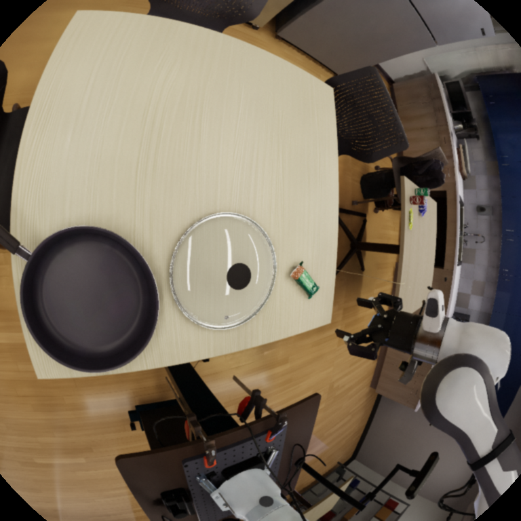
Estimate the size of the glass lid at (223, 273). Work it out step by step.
True size ≈ 27.5 cm
Edges: (223, 212), (223, 329)
Size in pixels = 329 − 212 = 117 px
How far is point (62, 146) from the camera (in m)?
0.297
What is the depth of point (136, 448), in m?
1.058
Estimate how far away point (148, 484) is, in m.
0.317
